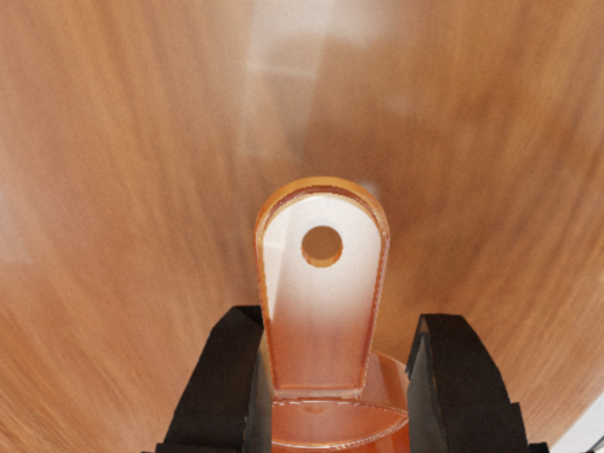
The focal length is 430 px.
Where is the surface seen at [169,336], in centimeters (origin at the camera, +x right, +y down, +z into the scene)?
(-4.2, 3.4, 12.6)

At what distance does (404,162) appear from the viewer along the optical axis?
90mm

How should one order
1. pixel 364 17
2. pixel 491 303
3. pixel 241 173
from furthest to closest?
pixel 491 303 > pixel 241 173 > pixel 364 17

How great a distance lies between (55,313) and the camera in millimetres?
122

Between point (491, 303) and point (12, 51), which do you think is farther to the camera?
point (491, 303)

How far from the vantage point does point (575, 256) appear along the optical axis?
10.4 centimetres

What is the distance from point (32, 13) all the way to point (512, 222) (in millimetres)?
119

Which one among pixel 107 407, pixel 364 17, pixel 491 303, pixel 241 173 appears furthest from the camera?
pixel 107 407

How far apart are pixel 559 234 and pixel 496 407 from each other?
5.7cm

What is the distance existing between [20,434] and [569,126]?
28.5cm

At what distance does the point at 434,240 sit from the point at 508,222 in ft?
0.06

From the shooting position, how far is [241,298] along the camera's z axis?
11.5cm

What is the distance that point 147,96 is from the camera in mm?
81

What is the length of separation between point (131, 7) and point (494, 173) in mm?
83

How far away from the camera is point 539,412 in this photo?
6.31 inches

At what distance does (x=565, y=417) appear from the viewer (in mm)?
166

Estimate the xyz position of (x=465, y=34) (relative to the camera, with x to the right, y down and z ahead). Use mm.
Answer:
(30, -37, 72)

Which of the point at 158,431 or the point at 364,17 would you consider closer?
the point at 364,17

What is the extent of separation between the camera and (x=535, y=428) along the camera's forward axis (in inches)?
6.72

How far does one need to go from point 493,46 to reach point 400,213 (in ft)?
0.14

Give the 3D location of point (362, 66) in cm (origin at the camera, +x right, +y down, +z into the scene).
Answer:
(1.1, -3.1, 7.7)

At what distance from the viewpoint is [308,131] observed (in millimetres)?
86

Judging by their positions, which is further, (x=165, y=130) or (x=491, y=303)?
(x=491, y=303)
